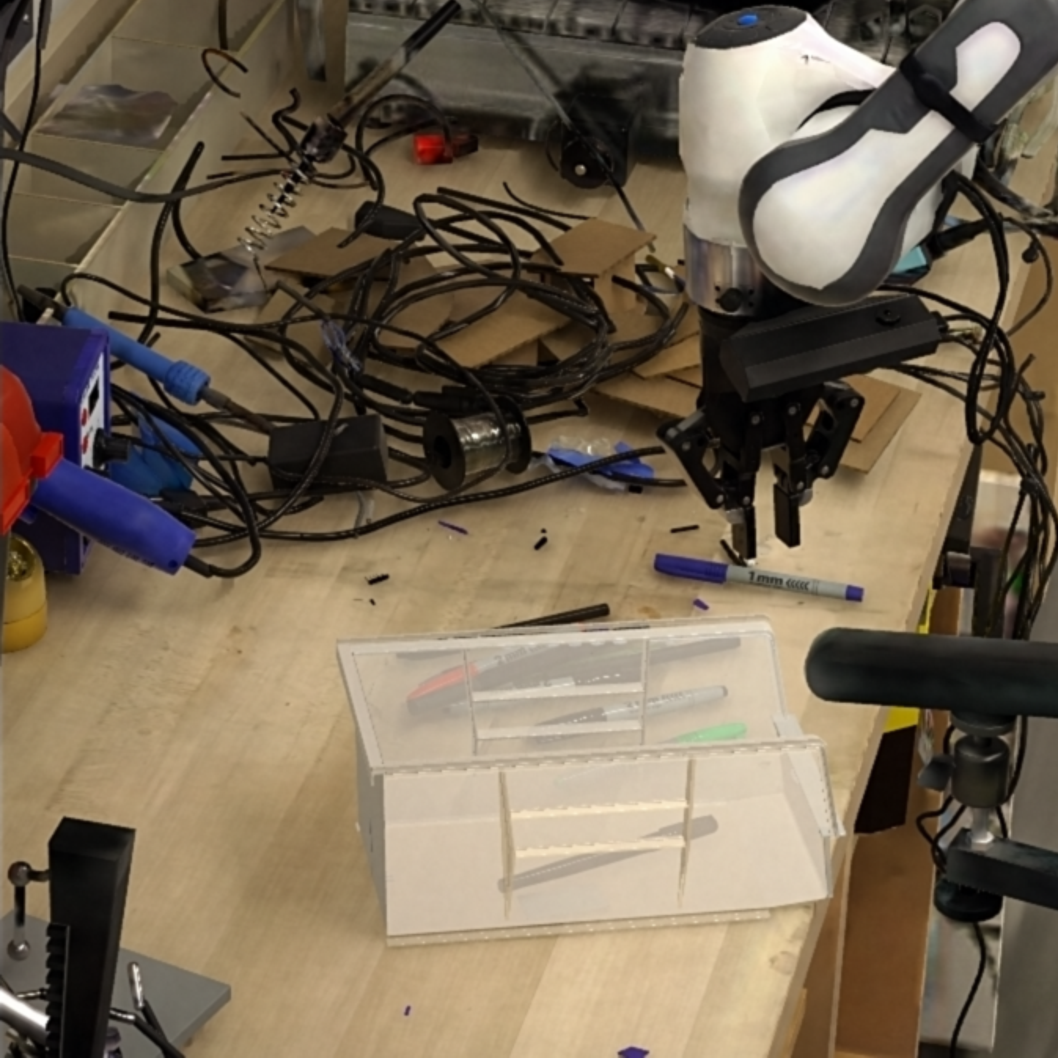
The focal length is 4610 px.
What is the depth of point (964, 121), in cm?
260.5
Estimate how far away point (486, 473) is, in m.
3.06
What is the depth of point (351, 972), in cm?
260.3
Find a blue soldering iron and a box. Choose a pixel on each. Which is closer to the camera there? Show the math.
Blue soldering iron: at (172, 374), depth ≈ 311.3 cm
Box: at (634, 818), depth ≈ 262.9 cm
Depths: 262.9 < 311.3
Answer: box
